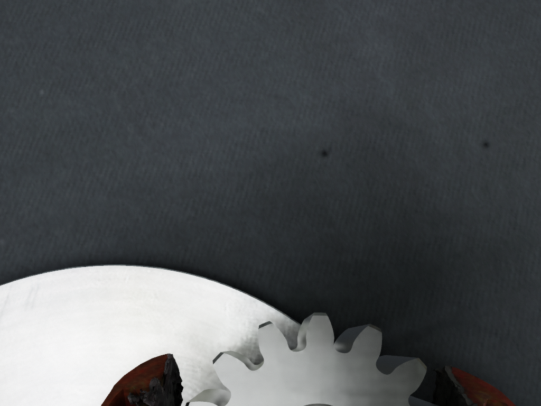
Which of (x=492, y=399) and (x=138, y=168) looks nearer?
(x=492, y=399)

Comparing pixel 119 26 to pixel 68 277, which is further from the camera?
pixel 119 26

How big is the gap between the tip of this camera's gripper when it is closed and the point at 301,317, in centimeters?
2.8

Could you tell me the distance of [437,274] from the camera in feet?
0.425

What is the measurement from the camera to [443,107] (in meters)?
0.140

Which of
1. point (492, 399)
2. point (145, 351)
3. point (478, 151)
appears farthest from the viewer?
point (478, 151)

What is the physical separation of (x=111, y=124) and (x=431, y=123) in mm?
78

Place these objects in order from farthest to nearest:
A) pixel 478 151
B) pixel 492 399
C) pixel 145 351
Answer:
pixel 478 151 > pixel 145 351 > pixel 492 399

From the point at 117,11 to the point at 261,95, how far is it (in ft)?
0.143

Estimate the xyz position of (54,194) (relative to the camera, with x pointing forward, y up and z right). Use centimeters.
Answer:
(13.3, 0.2, -5.1)

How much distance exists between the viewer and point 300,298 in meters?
0.128

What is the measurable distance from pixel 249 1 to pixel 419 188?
0.065 metres

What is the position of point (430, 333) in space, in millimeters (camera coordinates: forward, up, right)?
(126, -29, 36)

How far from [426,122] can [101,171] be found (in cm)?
7.9

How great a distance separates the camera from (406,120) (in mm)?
139

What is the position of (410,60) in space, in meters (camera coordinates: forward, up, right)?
(0.143, 0.036, 0.035)

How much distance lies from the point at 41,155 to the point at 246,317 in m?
0.063

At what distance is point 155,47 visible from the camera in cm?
14.3

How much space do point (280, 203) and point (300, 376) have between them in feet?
0.180

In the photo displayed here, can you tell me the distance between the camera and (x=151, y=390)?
0.082 metres

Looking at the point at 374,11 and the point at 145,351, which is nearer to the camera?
the point at 145,351

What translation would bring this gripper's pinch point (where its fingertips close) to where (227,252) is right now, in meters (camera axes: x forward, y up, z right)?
(0.031, 0.022, -0.017)

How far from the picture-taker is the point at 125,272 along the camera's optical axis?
121mm

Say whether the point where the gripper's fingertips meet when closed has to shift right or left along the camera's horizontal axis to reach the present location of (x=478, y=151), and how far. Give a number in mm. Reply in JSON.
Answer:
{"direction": "right", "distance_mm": 43}

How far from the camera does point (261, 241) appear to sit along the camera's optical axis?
0.131m

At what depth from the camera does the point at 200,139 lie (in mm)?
137
